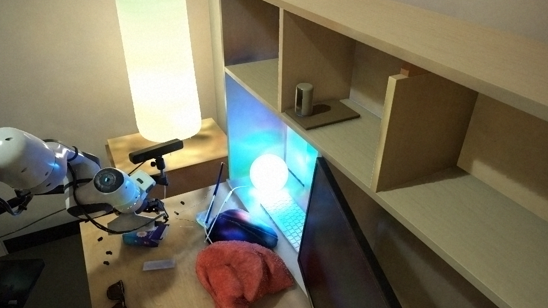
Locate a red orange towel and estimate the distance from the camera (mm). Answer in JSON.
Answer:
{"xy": [237, 275], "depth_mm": 1083}

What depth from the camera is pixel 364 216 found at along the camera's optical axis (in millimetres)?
1102

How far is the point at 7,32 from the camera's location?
1.759 m

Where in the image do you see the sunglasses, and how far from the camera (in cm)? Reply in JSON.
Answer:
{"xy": [114, 293], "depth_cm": 113.8}

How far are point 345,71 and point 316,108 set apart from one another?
13.1cm

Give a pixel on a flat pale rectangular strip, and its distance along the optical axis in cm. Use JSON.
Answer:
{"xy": [165, 264], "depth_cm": 123.5}

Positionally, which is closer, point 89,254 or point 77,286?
point 89,254

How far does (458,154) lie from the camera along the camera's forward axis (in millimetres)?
829

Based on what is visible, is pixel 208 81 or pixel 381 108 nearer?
pixel 381 108

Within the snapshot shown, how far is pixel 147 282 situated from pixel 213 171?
2.470 feet

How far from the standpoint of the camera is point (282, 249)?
4.194 ft

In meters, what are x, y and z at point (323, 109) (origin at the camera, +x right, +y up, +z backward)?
(0.129, 0.117, -1.049)

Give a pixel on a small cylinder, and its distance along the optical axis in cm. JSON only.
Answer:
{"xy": [305, 101], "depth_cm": 98.6}

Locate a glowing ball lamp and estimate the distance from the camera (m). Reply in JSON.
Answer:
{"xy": [269, 169], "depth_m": 1.443}

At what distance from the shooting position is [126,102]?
215.2cm

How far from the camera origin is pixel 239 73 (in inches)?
50.64

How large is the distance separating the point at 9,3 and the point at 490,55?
74.72 inches

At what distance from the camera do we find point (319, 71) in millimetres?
1039

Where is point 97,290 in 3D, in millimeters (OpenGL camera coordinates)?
(-510, -392, -1154)

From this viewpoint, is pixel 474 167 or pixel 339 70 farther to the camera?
pixel 339 70

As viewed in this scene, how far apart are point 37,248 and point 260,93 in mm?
1883

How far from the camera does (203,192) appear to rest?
1546mm

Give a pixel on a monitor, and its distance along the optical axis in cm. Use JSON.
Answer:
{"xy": [336, 251], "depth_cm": 77.2}
